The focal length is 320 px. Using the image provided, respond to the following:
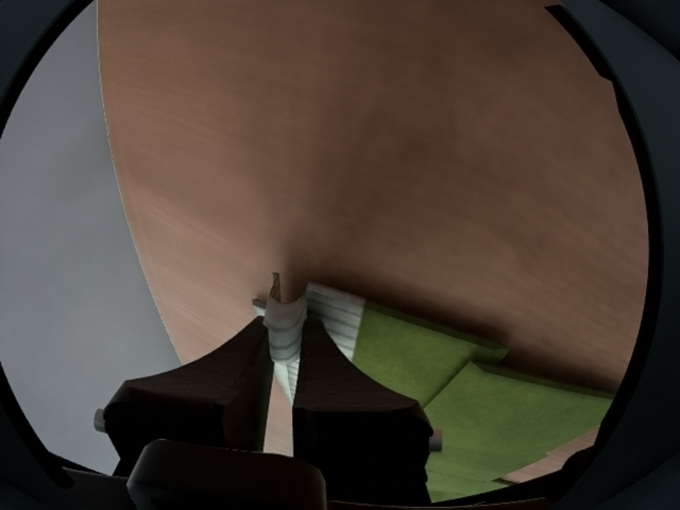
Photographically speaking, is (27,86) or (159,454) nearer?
(159,454)

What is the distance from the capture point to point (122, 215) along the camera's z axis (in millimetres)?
147

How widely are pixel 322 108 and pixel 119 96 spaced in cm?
8.8

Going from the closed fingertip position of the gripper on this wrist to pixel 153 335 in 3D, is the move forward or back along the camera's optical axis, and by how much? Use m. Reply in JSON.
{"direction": "forward", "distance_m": 0.100}

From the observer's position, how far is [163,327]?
231 mm

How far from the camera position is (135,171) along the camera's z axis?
0.388ft

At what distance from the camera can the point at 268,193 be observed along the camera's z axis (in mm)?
98

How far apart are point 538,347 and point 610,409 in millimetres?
106

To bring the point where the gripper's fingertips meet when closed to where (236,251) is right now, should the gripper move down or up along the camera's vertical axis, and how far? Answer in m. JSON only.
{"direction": "up", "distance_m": 0.033}

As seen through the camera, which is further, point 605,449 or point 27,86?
point 27,86

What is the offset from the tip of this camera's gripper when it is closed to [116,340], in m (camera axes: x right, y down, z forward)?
(-0.131, 0.026, 0.055)

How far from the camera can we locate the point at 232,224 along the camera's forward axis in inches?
4.51

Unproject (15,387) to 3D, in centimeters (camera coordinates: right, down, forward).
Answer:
(-16.5, 6.7, 9.3)

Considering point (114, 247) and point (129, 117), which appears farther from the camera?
point (114, 247)

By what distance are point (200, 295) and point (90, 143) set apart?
0.318 ft

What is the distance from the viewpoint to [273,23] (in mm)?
63

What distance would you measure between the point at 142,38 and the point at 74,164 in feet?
0.216

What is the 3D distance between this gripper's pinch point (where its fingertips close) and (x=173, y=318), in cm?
13.0

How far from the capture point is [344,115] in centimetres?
7.3

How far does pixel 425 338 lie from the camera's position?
0.101m

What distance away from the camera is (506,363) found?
0.350ft

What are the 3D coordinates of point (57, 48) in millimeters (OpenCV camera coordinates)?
(-103, -76, 68)

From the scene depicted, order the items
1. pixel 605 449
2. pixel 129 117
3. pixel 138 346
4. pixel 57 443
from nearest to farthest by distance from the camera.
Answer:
pixel 605 449, pixel 129 117, pixel 57 443, pixel 138 346

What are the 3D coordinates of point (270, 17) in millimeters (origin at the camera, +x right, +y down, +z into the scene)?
(-17, -57, 62)

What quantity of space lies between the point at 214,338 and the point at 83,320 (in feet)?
0.280

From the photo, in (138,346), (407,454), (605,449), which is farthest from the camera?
(138,346)

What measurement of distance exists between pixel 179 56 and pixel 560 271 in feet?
0.419
